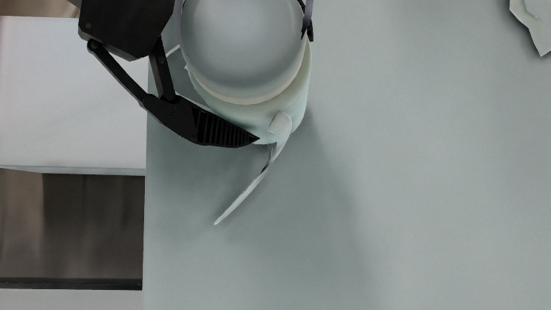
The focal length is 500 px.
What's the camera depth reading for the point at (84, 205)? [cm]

approximately 121.9 cm

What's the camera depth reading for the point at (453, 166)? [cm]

approximately 47.7 cm

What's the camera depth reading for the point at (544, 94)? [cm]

approximately 48.5 cm

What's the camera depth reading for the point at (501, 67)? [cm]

approximately 48.7 cm

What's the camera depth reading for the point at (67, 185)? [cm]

approximately 122.3 cm

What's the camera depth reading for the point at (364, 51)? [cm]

approximately 48.6 cm

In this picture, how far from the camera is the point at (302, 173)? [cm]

approximately 47.4 cm

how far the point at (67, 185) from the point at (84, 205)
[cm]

approximately 6.6 cm

